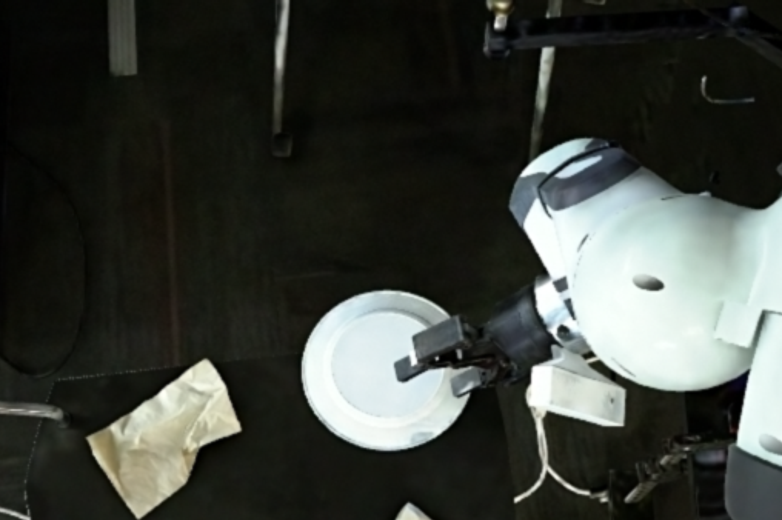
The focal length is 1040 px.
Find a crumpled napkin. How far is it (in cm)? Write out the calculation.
Pixel: (165, 431)
Opposite edges: (110, 479), (229, 400)
Apparent size = √((229 − 110)² + (479 − 400)²) = 143 px
Real size ≈ 15.3 cm
Depth = focal length × real size / apparent size = 1040 × 15.3 / 143 = 111.3 cm
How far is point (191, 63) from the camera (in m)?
2.194
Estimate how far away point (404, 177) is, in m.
2.081
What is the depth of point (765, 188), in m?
2.053
